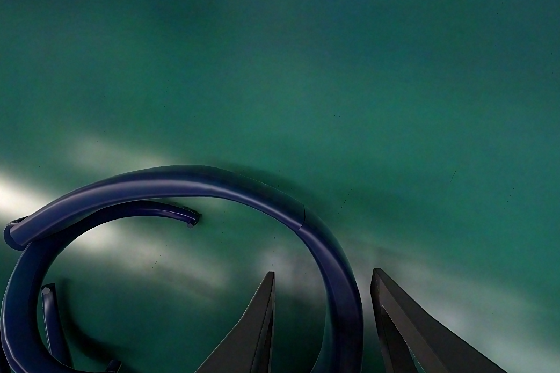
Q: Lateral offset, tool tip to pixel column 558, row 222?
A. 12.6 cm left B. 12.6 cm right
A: B. 12.6 cm right
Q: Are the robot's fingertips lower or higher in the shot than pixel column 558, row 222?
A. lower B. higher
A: A. lower
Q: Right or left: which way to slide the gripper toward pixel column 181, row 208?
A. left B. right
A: A. left
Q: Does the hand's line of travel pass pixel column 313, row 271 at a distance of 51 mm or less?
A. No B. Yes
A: B. Yes
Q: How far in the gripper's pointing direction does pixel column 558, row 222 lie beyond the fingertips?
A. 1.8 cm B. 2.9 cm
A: B. 2.9 cm
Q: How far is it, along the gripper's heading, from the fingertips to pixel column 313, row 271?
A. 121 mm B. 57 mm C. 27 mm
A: C. 27 mm
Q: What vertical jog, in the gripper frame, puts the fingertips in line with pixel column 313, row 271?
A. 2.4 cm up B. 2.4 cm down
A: B. 2.4 cm down
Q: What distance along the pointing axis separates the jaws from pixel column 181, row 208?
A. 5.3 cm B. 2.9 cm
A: A. 5.3 cm
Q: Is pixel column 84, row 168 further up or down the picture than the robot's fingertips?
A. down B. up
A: B. up
